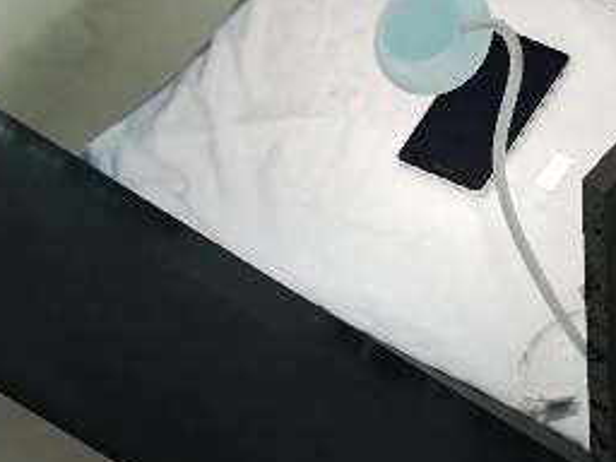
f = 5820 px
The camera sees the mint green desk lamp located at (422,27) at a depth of 14 feet.
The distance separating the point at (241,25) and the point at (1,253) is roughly 1 foot.
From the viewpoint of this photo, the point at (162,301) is 14 feet away.
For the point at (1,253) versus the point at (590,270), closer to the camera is the point at (590,270).
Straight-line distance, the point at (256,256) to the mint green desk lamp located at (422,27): 1 foot.
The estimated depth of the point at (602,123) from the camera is 15 feet.
